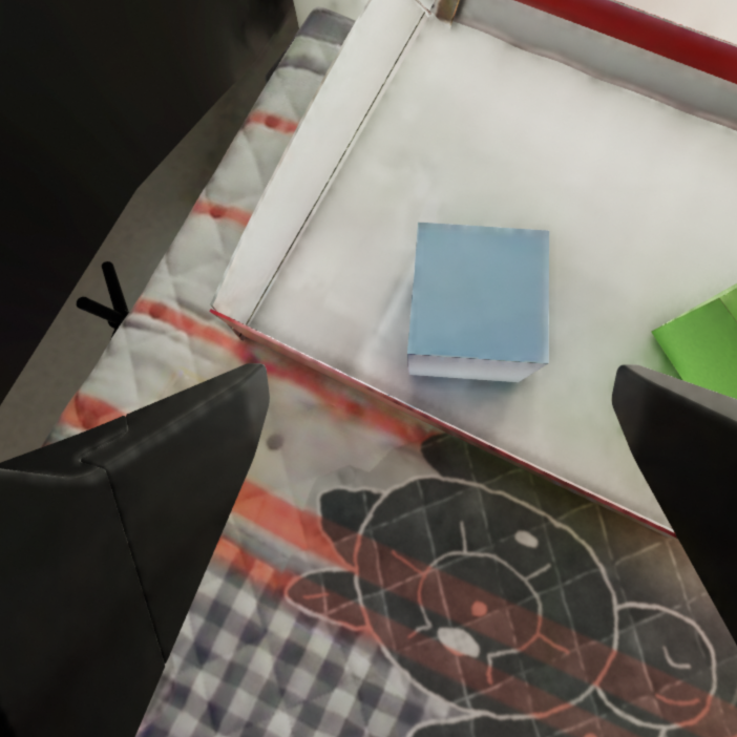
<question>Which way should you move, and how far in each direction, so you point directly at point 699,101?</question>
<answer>Jog 16.7 cm to the right and 7.5 cm up.</answer>
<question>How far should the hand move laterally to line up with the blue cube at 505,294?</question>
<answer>Estimate: 3.4 cm to the right.</answer>
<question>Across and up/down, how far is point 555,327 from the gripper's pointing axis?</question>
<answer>To line the gripper up with point 555,327 in its own frame, it should move 7.4 cm to the right and 4.1 cm down.</answer>
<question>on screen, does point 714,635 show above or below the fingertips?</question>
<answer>In the image, point 714,635 is below the fingertips.</answer>
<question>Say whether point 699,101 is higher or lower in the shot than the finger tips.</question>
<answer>Point 699,101 is higher in the shot.</answer>
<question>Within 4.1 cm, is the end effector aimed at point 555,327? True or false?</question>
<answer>false</answer>
